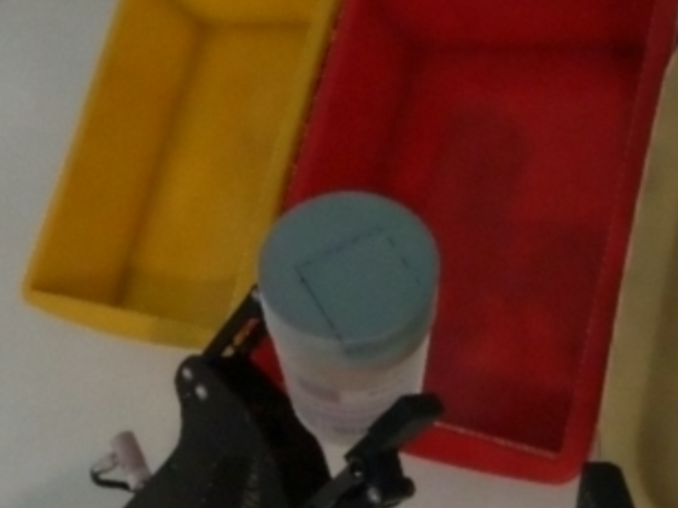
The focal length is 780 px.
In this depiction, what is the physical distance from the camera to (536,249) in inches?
16.21

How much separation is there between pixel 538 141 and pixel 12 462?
1.423 feet

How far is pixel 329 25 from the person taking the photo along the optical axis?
44.4cm

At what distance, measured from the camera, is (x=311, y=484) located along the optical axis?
278 millimetres

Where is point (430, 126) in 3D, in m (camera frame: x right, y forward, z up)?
(0.055, 0.469, 0.076)

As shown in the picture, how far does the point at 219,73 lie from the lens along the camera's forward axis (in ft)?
1.88

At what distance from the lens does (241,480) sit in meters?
0.16

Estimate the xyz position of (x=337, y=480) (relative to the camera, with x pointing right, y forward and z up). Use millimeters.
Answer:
(0, 248, -73)

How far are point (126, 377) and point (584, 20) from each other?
1.214 ft

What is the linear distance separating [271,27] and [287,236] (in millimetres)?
378

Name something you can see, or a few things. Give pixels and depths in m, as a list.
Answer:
- jar [342,421]: 0.241 m

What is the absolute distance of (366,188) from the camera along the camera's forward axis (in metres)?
0.47

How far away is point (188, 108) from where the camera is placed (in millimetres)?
580

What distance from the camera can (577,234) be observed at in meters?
0.40
